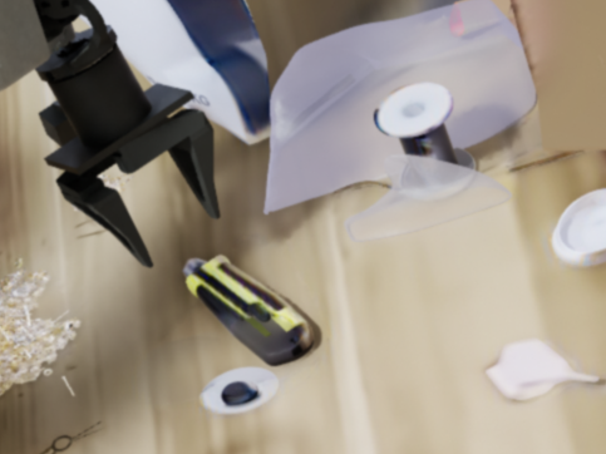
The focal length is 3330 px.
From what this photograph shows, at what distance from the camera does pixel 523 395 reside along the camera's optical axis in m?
2.28

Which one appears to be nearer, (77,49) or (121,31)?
(77,49)

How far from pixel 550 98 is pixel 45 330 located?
42.2 centimetres

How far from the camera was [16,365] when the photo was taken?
247.4 centimetres

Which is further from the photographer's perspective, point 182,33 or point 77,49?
point 182,33

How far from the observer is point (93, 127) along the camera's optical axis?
93.18 inches

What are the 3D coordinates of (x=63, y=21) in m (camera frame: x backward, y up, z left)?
(-2.338, 0.144, 0.168)

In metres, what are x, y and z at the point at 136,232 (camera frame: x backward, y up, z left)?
(-2.388, -0.004, 0.120)

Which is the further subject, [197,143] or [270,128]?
[270,128]

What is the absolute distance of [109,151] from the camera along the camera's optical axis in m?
2.36

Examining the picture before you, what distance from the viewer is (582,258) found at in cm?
236.7

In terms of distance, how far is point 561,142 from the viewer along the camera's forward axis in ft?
7.65

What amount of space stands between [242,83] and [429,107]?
7.38 inches

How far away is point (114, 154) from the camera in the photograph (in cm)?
237.8

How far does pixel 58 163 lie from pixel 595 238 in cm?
38.8

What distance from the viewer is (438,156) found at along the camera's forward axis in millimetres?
2467

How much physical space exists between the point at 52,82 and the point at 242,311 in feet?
0.72
